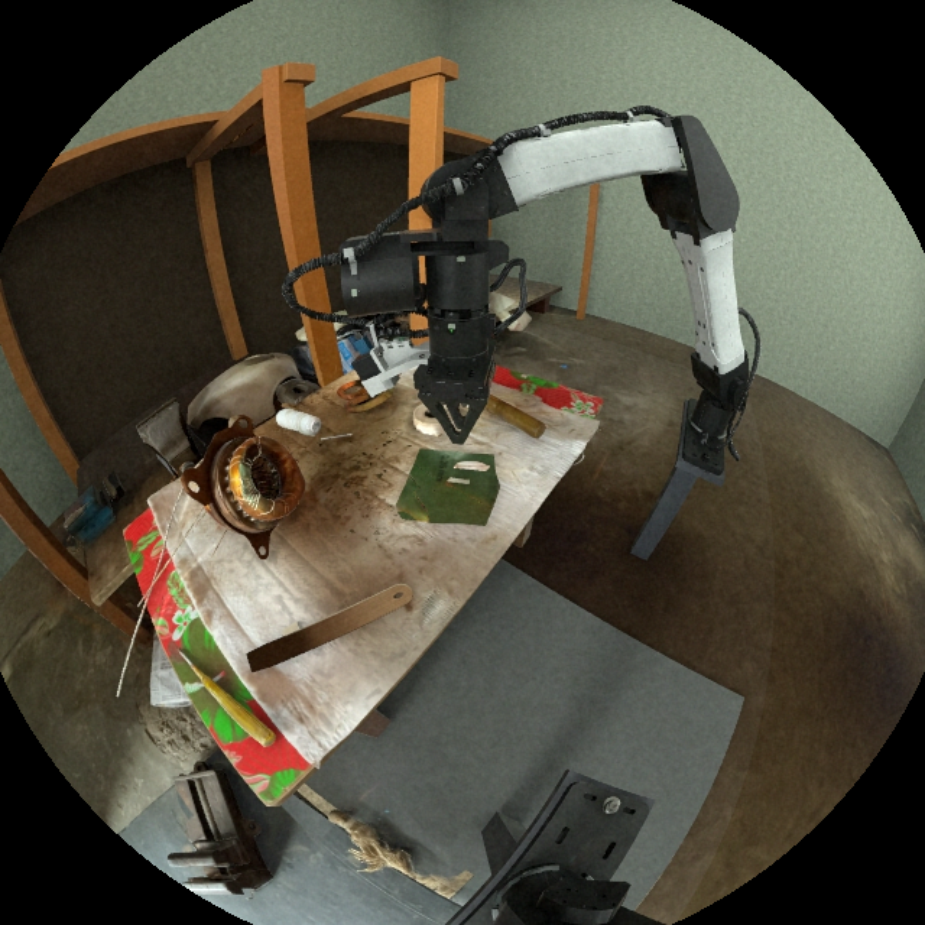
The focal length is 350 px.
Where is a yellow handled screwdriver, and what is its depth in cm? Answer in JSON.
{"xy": [240, 717], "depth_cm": 18.4}
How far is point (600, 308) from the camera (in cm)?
189.7
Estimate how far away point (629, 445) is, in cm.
97.7
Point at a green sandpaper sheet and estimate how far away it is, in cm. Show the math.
Position in the image: (450, 506)
Edges: (406, 483), (498, 491)
Size in pixels = √((498 − 406)² + (491 − 483)²) = 92 px
Real size ≈ 10.5 cm
Depth = focal length × real size / size in pixels = 350 × 10.5 / 92 = 39.9 cm
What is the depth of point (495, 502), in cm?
37.5
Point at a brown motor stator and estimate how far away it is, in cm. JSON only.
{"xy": [246, 484], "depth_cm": 27.5}
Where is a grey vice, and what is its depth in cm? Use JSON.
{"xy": [220, 775], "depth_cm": 30.7}
